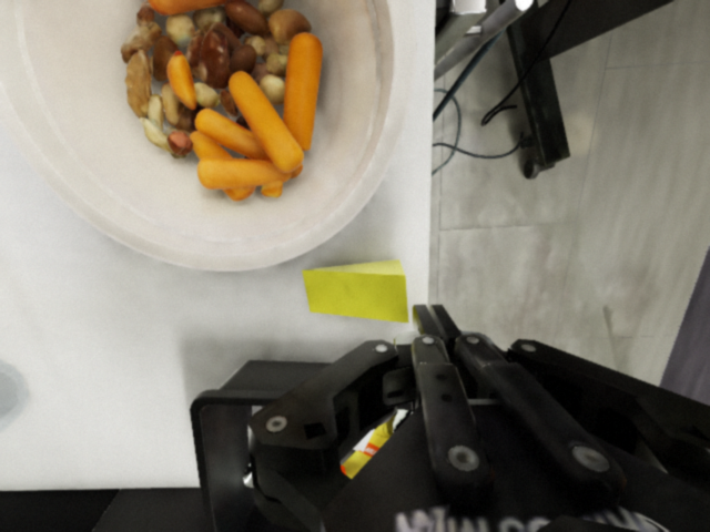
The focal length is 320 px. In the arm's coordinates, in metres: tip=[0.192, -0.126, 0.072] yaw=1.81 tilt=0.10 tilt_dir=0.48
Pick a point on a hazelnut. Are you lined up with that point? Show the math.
Hazelnut: at (275, 95)
Going straight down, the gripper lands at: (413, 291)
Error right in the picture ~ -0.073 m
Error up in the picture ~ 0.111 m
Picture right, in the arm's axes = (cos(yaw), sin(yaw)) = (cos(1.81), sin(1.81)) = (-0.237, 0.972)
Picture up, in the arm's axes = (-sin(yaw), cos(yaw)) = (-0.972, -0.237)
Move = error right * picture right + error up * picture up = -0.073 * (-0.237, 0.972) + 0.111 * (-0.972, -0.237) = (-0.091, -0.097) m
New position = tip + move = (0.192, -0.126) + (-0.091, -0.097) = (0.101, -0.223) m
Distance to move = sqrt((-0.091)**2 + (-0.097)**2) = 0.133 m
Lined up (within 0.02 m)? 0.133 >= 0.02, so no
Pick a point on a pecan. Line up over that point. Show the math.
Pecan: at (213, 52)
Going straight down, the gripper lands at: (413, 291)
Error right in the picture ~ -0.098 m
Error up in the picture ~ 0.129 m
Picture right, in the arm's axes = (cos(yaw), sin(yaw)) = (cos(1.81), sin(1.81)) = (-0.237, 0.972)
Picture up, in the arm's axes = (-sin(yaw), cos(yaw)) = (-0.972, -0.237)
Move = error right * picture right + error up * picture up = -0.098 * (-0.237, 0.972) + 0.129 * (-0.972, -0.237) = (-0.102, -0.126) m
New position = tip + move = (0.192, -0.126) + (-0.102, -0.126) = (0.090, -0.252) m
Distance to move = sqrt((-0.102)**2 + (-0.126)**2) = 0.162 m
Lined up already (within 0.02 m)? 0.162 >= 0.02, so no
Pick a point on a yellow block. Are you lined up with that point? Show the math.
Yellow block: at (368, 299)
Going straight down, the gripper lands at: (413, 291)
Error right in the picture ~ -0.029 m
Error up in the picture ~ 0.003 m
Picture right, in the arm's axes = (cos(yaw), sin(yaw)) = (cos(1.81), sin(1.81)) = (-0.237, 0.972)
Picture up, in the arm's axes = (-sin(yaw), cos(yaw)) = (-0.972, -0.237)
Move = error right * picture right + error up * picture up = -0.029 * (-0.237, 0.972) + 0.003 * (-0.972, -0.237) = (0.004, -0.029) m
New position = tip + move = (0.192, -0.126) + (0.004, -0.029) = (0.196, -0.155) m
Distance to move = sqrt(0.004**2 + (-0.029)**2) = 0.029 m
Lined up (within 0.02 m)? 0.029 >= 0.02, so no
